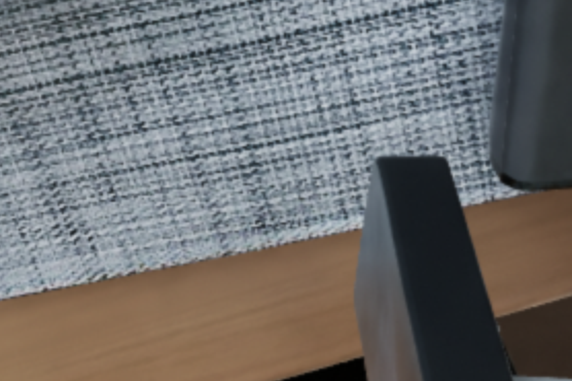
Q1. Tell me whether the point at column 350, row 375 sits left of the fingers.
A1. No.

